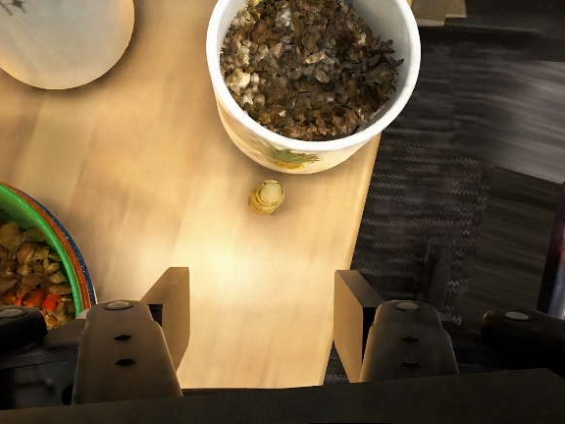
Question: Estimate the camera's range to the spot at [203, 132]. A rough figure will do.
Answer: roughly 10 in

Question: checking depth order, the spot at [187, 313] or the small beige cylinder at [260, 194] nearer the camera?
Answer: the spot at [187, 313]

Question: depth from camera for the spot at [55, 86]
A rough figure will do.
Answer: roughly 9 in

